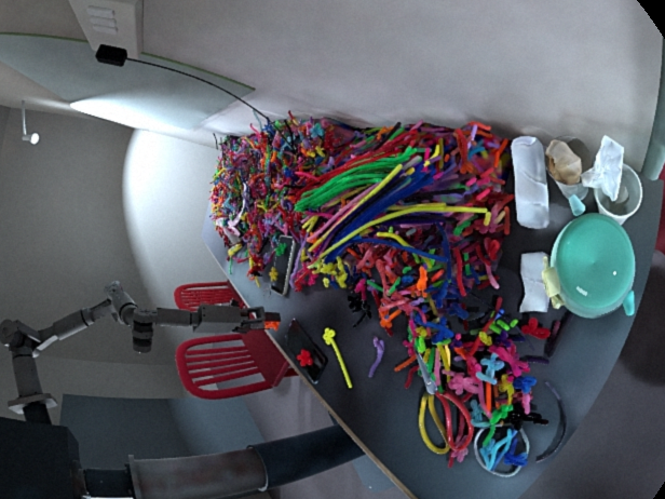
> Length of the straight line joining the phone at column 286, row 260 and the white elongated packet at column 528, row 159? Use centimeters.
Around 62.4 centimeters.
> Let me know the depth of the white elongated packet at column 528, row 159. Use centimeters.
Around 29.6 centimeters.
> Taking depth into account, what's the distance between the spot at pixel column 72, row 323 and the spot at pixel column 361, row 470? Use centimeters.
Around 127.5 centimeters.
